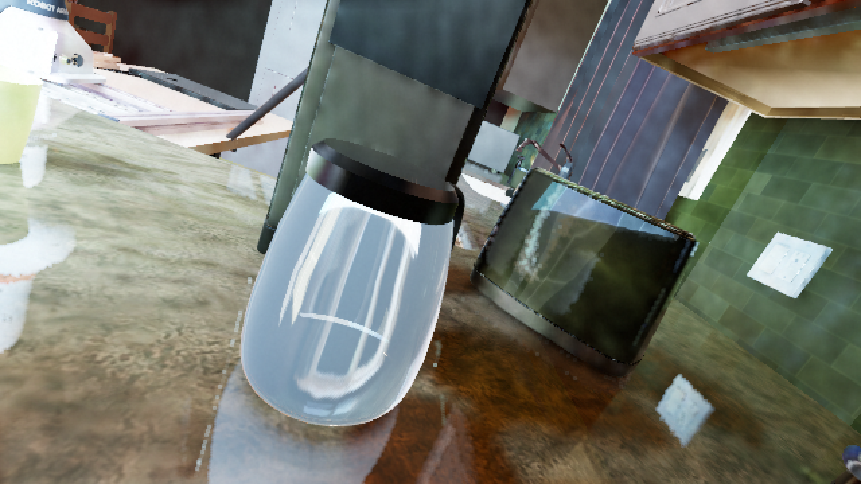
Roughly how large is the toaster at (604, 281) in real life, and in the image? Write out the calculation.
Actual size ≈ 23.0 cm
Edges: (492, 228), (665, 311)
Apparent size = √((665 - 492)² + (311 - 228)²) = 192 px
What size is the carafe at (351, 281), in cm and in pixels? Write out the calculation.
Actual size ≈ 17.0 cm
Edges: (305, 421), (394, 157)
Apparent size = √((394 - 305)² + (421 - 157)²) = 279 px
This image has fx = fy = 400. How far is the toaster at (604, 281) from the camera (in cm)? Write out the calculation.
Distance = focal length × actual size / apparent size = 400 × 23.0 / 192 = 47.9 cm
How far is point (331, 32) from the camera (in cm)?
35.9
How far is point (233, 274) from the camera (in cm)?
36.8
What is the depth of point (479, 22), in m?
0.384
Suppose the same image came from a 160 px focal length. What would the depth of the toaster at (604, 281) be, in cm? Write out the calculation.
Distance = focal length × actual size / apparent size = 160 × 23.0 / 192 = 19.2 cm
